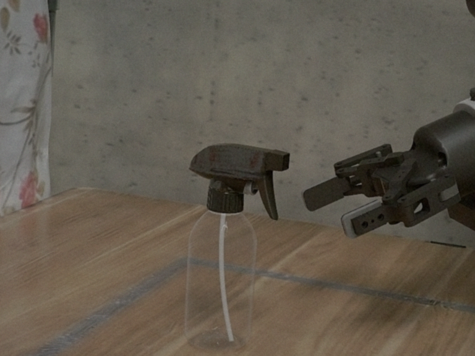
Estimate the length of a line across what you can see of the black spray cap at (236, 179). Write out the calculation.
True size: about 6.0 cm
Edge pixels: (232, 213), (242, 144)
Apparent size = sqrt((242 - 232)^2 + (213 - 144)^2) = 70 px
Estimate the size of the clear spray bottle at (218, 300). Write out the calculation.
True size: about 12.0 cm
Edge pixels: (216, 351), (224, 213)
Apparent size = sqrt((224 - 216)^2 + (351 - 213)^2) = 138 px
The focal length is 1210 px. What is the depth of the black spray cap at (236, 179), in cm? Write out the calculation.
Distance from the camera = focal length * true size / apparent size = 1210 * 6.0 / 70 = 103.7 cm
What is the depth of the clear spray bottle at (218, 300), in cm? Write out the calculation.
Distance from the camera = focal length * true size / apparent size = 1210 * 12.0 / 138 = 105.2 cm
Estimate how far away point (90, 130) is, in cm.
158.7
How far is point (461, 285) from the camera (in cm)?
128.8
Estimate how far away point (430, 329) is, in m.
1.149
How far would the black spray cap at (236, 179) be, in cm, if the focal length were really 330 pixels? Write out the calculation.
Distance from the camera = focal length * true size / apparent size = 330 * 6.0 / 70 = 28.3 cm
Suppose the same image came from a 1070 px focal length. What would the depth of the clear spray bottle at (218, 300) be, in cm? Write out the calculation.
Distance from the camera = focal length * true size / apparent size = 1070 * 12.0 / 138 = 93.0 cm
